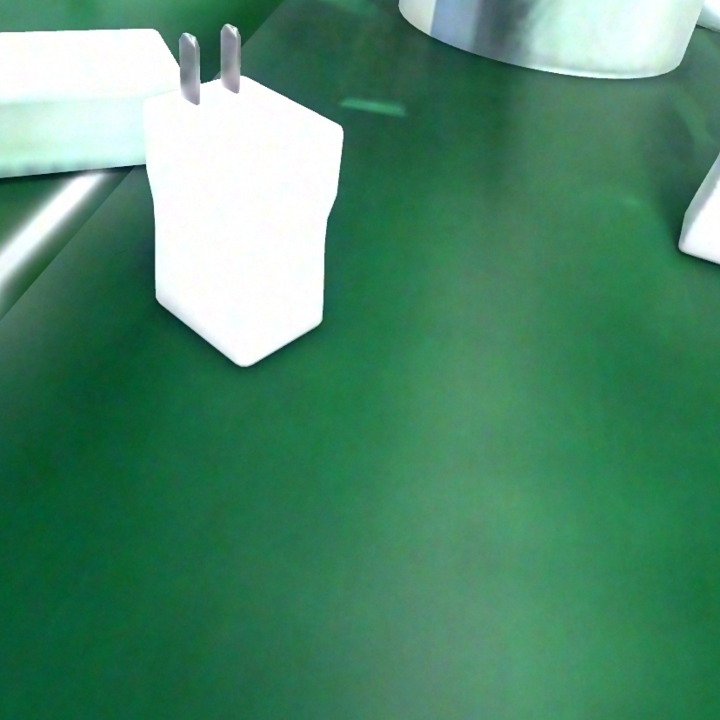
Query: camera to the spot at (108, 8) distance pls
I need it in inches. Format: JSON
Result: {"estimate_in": 15.7}
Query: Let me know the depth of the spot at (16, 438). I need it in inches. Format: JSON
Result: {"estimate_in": 7.1}
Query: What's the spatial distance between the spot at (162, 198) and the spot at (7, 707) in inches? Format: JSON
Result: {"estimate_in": 4.6}
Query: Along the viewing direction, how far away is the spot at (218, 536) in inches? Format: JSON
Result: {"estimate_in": 6.6}
